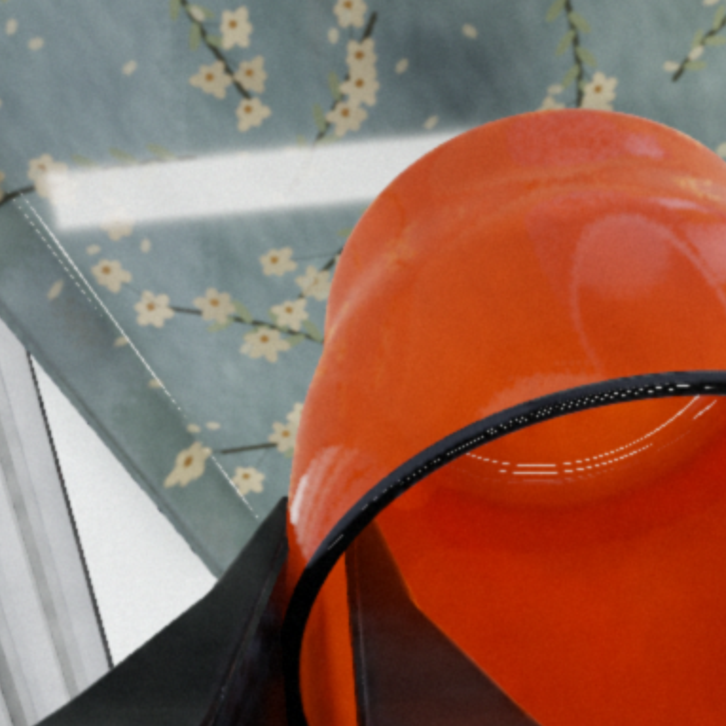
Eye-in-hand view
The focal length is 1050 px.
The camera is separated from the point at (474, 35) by 28 cm.
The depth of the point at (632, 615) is 18 cm.
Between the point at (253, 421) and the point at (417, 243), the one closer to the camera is the point at (417, 243).
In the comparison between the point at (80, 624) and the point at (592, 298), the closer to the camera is the point at (592, 298).
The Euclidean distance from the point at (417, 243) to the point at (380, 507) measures 5 cm.
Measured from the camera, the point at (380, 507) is 11 cm away.
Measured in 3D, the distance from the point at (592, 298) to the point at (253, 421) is 23 cm.
